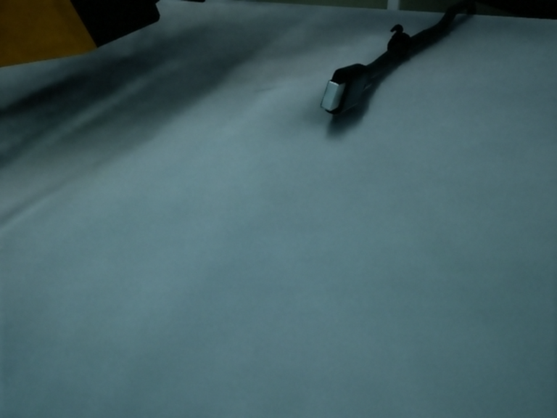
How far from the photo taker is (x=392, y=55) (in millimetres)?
189

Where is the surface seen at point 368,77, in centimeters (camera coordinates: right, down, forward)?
(3.3, -4.9, 16.4)

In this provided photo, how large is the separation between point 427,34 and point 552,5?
11.8 cm

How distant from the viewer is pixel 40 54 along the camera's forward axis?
0.121 m

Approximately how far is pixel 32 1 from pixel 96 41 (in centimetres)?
2.1

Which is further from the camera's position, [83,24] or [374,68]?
[374,68]

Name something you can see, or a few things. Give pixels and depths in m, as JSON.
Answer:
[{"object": "black cable connector", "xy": [345, 80], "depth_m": 0.140}]

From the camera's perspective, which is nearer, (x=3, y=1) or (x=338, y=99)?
(x=3, y=1)

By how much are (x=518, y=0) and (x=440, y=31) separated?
4.34 inches

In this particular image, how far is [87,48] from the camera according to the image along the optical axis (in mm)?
126

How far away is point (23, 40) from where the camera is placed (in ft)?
0.381

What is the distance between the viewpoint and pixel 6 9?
0.109 meters

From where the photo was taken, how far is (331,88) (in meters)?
0.135

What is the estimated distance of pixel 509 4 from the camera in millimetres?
299

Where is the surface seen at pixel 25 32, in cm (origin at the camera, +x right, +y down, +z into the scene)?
(-6.6, -4.6, 11.5)

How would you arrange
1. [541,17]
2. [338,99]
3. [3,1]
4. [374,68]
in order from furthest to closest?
[541,17], [374,68], [338,99], [3,1]

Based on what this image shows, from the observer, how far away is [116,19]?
0.441ft
